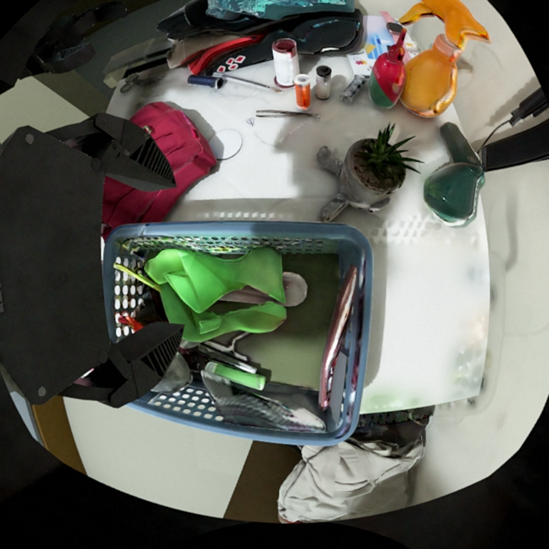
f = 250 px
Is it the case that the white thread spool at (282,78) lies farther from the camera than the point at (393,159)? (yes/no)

Yes

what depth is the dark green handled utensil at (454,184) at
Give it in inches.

8

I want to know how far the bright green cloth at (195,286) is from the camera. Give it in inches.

9

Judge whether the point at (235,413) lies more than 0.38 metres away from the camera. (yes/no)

No

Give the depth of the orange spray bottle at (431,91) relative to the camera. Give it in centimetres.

21

